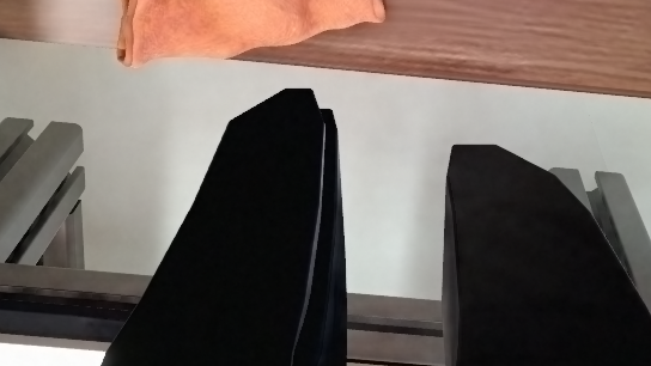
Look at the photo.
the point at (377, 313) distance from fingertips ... 0.255 m
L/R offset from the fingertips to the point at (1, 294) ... left by 0.151 m
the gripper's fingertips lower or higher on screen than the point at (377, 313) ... higher
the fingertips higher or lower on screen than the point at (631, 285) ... higher
